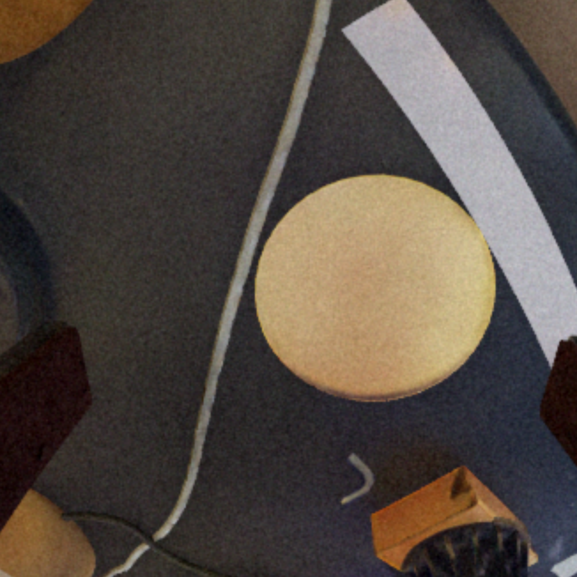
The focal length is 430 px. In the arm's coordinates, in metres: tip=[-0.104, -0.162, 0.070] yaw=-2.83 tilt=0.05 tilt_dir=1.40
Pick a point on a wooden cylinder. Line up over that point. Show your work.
Wooden cylinder: at (379, 317)
Where the gripper would land: (324, 274)
Gap right in the picture ≈ 0.017 m
Gap up in the picture ≈ -0.013 m
Picture right, in the arm's axes = (cos(yaw), sin(yaw)) = (cos(-2.83), sin(-2.83)) = (-0.952, -0.307)
Picture up, in the arm's axes = (-sin(yaw), cos(yaw)) = (0.307, -0.952)
Move = gap right × picture right + gap up × picture up = 0.017 × (-0.952, -0.307) + (-0.013) × (0.307, -0.952) = (-0.020, 0.007) m
New position = tip + move = (-0.104, -0.162) + (-0.020, 0.007) = (-0.124, -0.155) m
Distance to move = √((-0.020)² + 0.007²) = 0.021 m
Lined up before the move (within 0.02 m)? 0.021 ≥ 0.02, so no
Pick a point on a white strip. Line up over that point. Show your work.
White strip: at (553, 284)
Where the gripper would land: (324, 274)
Gap right in the picture ≈ 0.072 m
Gap up in the picture ≈ 0.002 m
Picture right, in the arm's axes = (cos(yaw), sin(yaw)) = (cos(-2.83), sin(-2.83)) = (-0.952, -0.307)
Picture up, in the arm's axes = (-sin(yaw), cos(yaw)) = (0.307, -0.952)
Move = gap right × picture right + gap up × picture up = 0.072 × (-0.952, -0.307) + 0.002 × (0.307, -0.952) = (-0.068, -0.024) m
New position = tip + move = (-0.104, -0.162) + (-0.068, -0.024) = (-0.172, -0.186) m
Distance to move = √((-0.068)² + (-0.024)²) = 0.072 m
Lined up before the move (within 0.02 m)? 0.072 ≥ 0.02, so no
